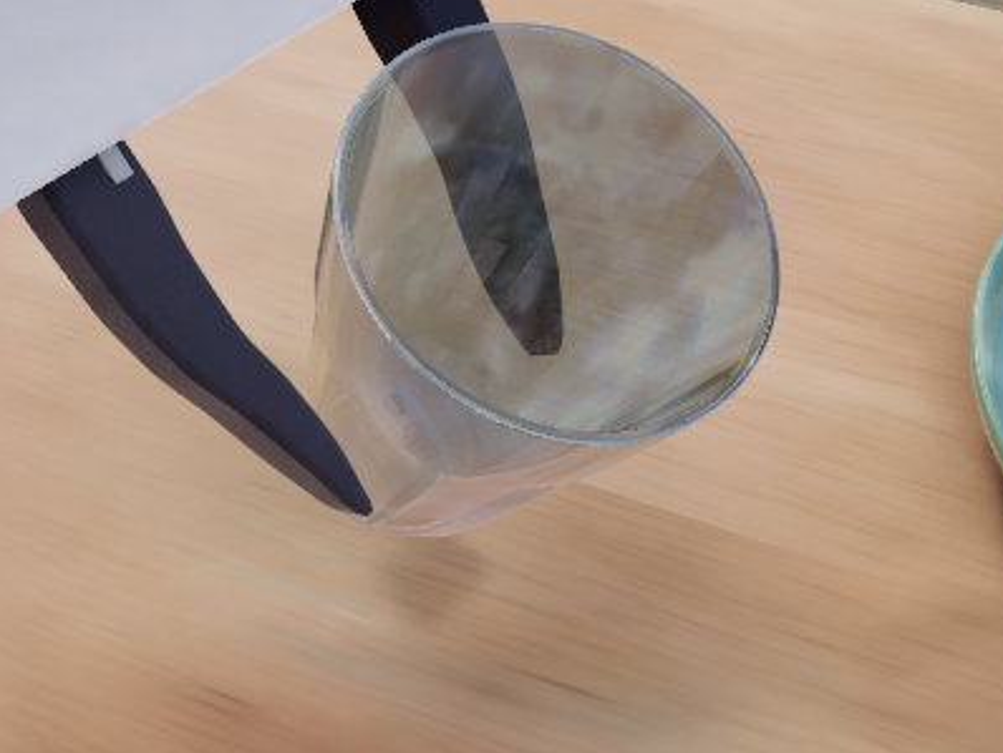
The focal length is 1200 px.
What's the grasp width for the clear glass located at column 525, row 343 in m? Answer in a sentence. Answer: I'd say 0.090 m.
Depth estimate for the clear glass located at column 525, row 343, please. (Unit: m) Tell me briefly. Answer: 0.301 m, roughly.
